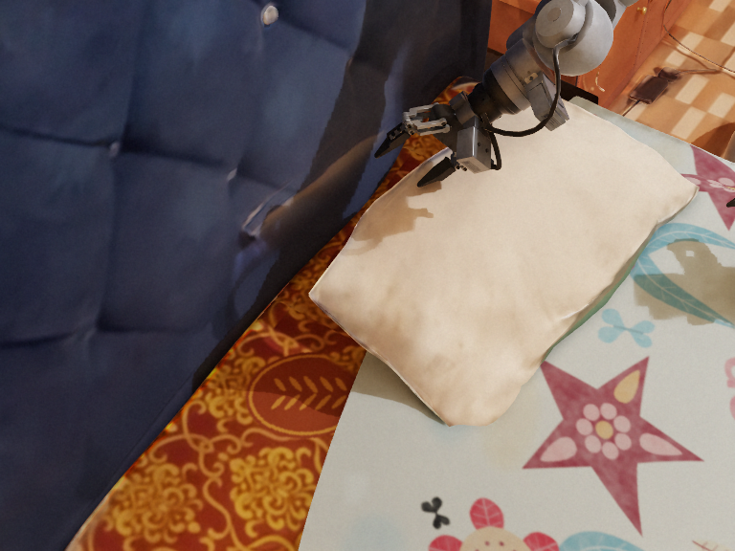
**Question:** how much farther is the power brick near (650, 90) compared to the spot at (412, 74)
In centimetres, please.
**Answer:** 75.4 cm

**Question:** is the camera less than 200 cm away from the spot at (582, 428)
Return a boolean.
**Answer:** true

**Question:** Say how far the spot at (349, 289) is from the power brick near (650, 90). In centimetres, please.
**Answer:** 142.4 cm

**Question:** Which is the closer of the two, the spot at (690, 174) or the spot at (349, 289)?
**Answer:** the spot at (349, 289)

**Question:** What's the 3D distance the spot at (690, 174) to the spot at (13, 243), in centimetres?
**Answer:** 102.9 cm

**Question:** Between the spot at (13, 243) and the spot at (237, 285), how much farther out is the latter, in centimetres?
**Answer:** 37.2 cm

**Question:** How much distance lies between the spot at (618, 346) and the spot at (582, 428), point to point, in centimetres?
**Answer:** 14.1 cm

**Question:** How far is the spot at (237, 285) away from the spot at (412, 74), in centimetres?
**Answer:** 50.1 cm

